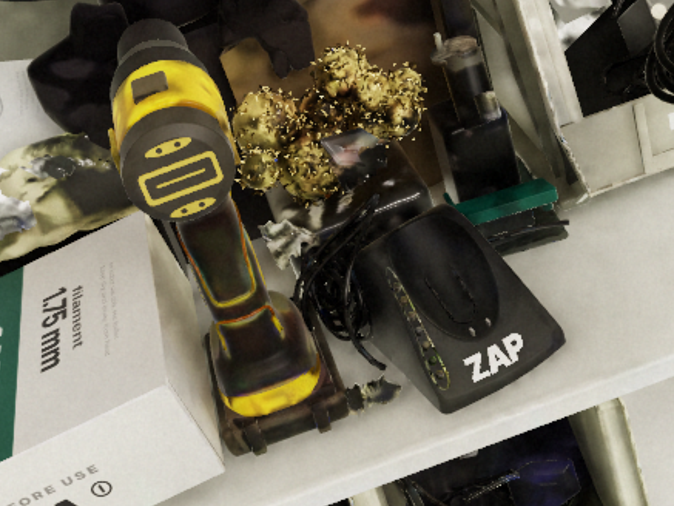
**Please identify which of the white filament box @ (25, 378) and the yellow black drill @ (181, 159) is nearest the camera.**
the yellow black drill

**In this image, is the black charger @ (488, 338) over 370 millimetres away from the camera?**
yes

**which one closer to camera, the surface at (202, 0) or the surface at (205, 116)?**
the surface at (205, 116)

**Is the surface at (168, 472) nearer the camera than the surface at (87, 229), or is it the reverse?**
the surface at (168, 472)

